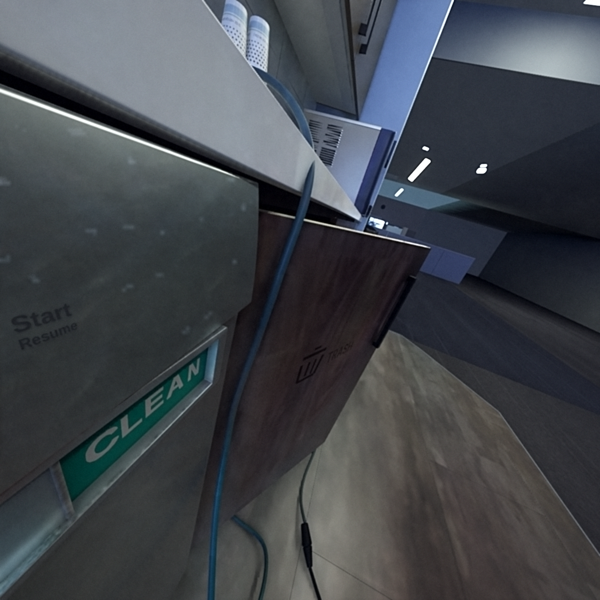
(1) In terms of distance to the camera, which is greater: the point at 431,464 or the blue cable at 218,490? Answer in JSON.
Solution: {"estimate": "point at 431,464"}
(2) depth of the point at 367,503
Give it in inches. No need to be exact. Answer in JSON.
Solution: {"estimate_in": 28}
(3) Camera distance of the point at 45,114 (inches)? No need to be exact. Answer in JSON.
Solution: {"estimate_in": 2}
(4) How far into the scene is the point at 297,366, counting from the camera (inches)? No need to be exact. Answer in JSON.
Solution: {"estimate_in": 14}
